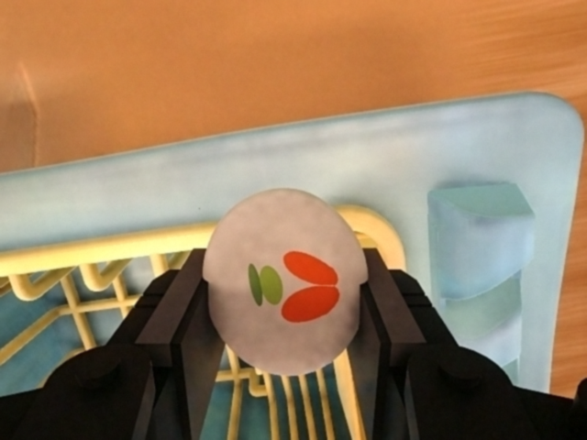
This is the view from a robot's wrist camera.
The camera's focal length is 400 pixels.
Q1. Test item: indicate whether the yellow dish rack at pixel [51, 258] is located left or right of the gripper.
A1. Left

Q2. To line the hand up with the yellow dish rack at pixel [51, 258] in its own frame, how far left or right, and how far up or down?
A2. 7.9 cm to the left / 1.1 cm down

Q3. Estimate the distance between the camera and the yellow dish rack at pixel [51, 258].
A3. 13.3 cm

